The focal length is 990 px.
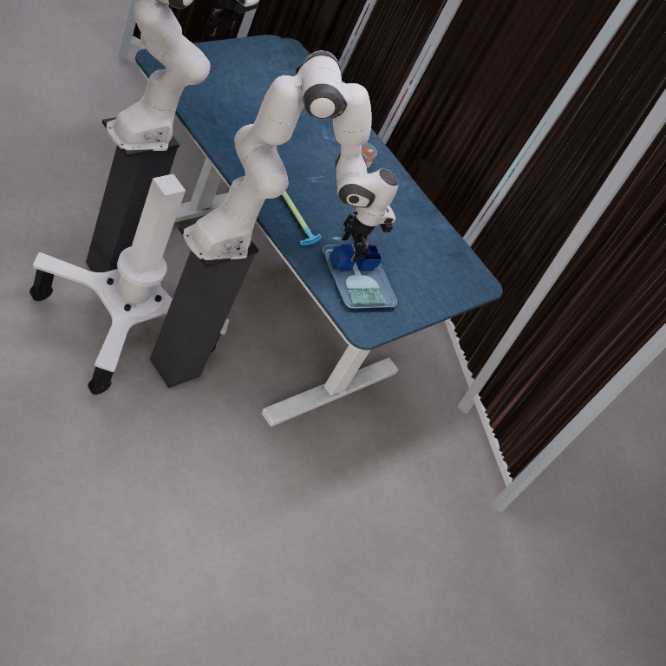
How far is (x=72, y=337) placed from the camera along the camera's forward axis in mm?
3596

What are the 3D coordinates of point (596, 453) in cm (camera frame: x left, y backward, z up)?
(-112.1, -420.1, -51.5)

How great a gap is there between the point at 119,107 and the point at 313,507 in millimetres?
2101

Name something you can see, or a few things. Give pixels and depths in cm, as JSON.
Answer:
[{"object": "blue block", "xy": [338, 252], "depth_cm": 321.3}, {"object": "hand brush", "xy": [355, 282], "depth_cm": 323.5}]

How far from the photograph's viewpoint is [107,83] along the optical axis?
4.55 meters

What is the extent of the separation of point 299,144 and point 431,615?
5.702 feet

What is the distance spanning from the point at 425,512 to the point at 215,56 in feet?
6.21

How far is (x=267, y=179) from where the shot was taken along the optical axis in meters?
2.83

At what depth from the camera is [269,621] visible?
125.45 inches

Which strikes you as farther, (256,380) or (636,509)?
(636,509)

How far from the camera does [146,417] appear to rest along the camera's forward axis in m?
3.50

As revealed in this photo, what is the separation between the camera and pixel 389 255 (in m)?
3.40

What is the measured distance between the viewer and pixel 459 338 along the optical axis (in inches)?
163.01

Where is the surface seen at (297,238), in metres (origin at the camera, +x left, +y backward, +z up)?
(0.117, -3.282, 0.316)

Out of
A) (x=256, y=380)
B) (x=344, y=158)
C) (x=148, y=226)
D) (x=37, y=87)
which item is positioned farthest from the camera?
(x=37, y=87)

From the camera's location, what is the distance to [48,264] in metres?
3.51

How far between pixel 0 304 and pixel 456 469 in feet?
6.00

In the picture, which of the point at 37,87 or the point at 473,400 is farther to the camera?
the point at 37,87
